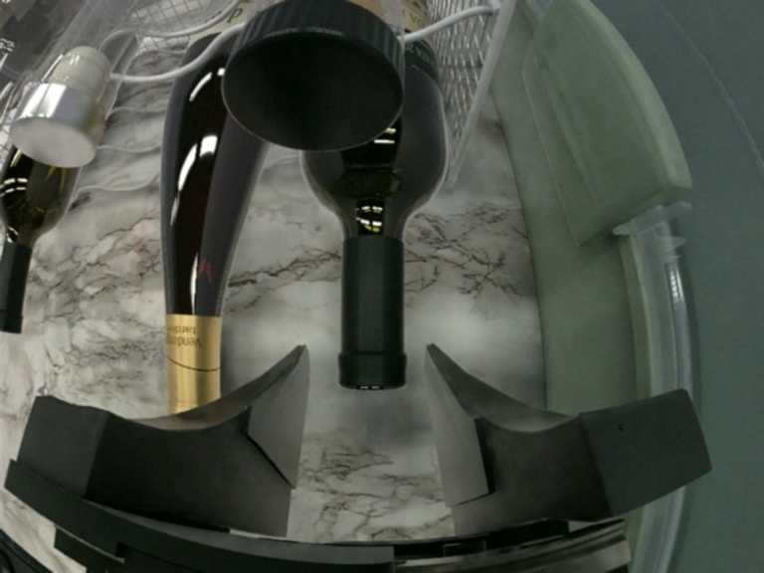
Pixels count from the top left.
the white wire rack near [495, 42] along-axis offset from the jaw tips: 0.046 meters
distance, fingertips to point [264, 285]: 0.084 meters
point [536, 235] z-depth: 0.179 meters
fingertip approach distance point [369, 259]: 0.022 meters
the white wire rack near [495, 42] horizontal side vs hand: right
